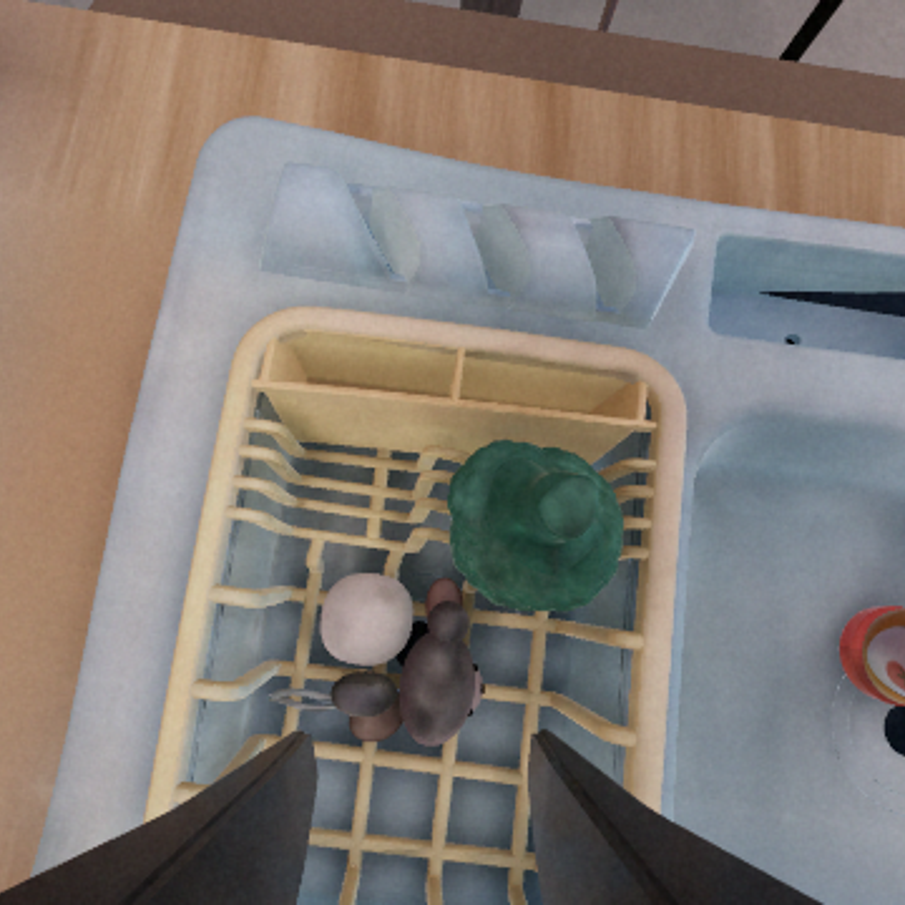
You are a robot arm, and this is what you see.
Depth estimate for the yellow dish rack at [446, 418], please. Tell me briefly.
20.9 centimetres from the camera.

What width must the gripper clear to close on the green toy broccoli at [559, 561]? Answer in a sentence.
That'd be about 4.7 centimetres.

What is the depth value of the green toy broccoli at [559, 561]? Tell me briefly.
18.1 centimetres or so.

